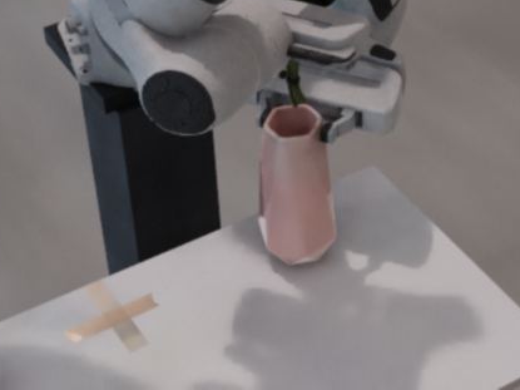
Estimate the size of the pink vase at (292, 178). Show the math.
True span ≈ 19.8 cm
Edge pixels: (285, 105), (301, 263)
Apparent span = √((301 − 285)² + (263 − 105)²) = 159 px
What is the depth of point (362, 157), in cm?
303.6
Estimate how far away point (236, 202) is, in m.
2.939
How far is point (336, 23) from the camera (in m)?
1.438
